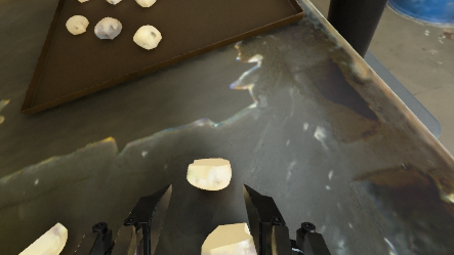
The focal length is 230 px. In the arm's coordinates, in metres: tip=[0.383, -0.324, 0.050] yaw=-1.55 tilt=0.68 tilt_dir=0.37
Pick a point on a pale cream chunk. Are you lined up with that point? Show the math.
Pale cream chunk: at (213, 179)
Going straight down, the gripper lands at: (225, 200)
Error right in the picture ≈ -0.002 m
Error up in the picture ≈ 0.012 m
Picture right, in the arm's axes = (cos(yaw), sin(yaw)) = (cos(-1.55), sin(-1.55)) = (0.021, -1.000)
Picture up, in the arm's axes = (-sin(yaw), cos(yaw)) = (1.000, 0.021)
Move = error right × picture right + error up × picture up = -0.002 × (0.021, -1.000) + 0.012 × (1.000, 0.021) = (0.012, 0.002) m
New position = tip + move = (0.383, -0.324) + (0.012, 0.002) = (0.395, -0.322) m
Length of the move = √(0.012² + 0.002²) = 0.012 m
Lined up (within 0.02 m)? 0.012 < 0.02, so yes
